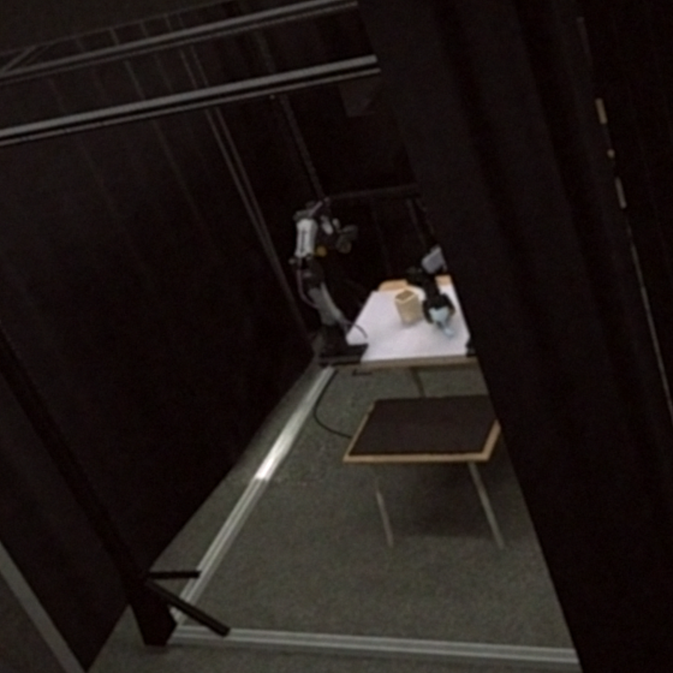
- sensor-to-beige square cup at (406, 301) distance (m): 4.6
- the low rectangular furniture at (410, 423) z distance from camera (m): 4.5
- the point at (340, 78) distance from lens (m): 2.9
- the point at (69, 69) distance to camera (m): 3.9
